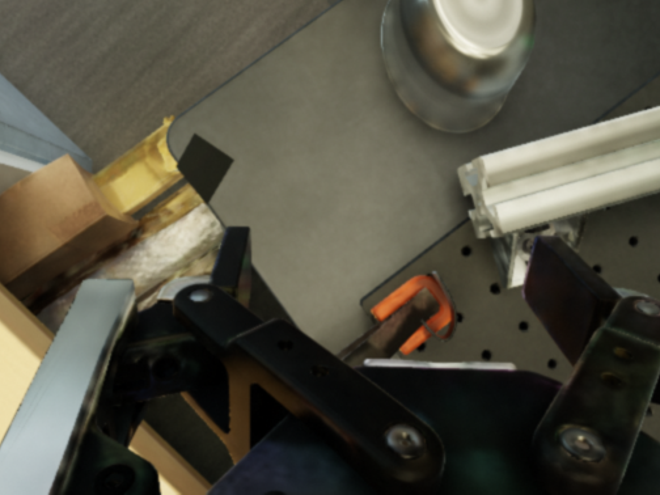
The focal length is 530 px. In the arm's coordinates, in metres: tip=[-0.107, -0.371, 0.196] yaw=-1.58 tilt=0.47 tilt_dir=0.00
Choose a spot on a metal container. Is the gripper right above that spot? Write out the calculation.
Metal container: at (489, 16)
Spot straight below the gripper: (349, 243)
Offset right in the picture: about 0.055 m
Offset up in the picture: about 0.105 m
Picture right, in the arm's axes = (cos(yaw), sin(yaw)) = (cos(-1.58), sin(-1.58)) = (-0.009, -1.000)
Picture up, in the arm's axes = (-sin(yaw), cos(yaw)) = (1.000, -0.009)
Move = offset right * picture right + offset up * picture up = 0.055 * (-0.009, -1.000) + 0.105 * (1.000, -0.009) = (0.105, -0.056) m
Goal = tip + move = (-0.107, -0.371) + (0.105, -0.056) = (-0.002, -0.427) m
Distance to move = sqrt(0.105^2 + (-0.056)^2) = 0.119 m
Lined up (within 0.02 m)? 0.119 >= 0.02, so no
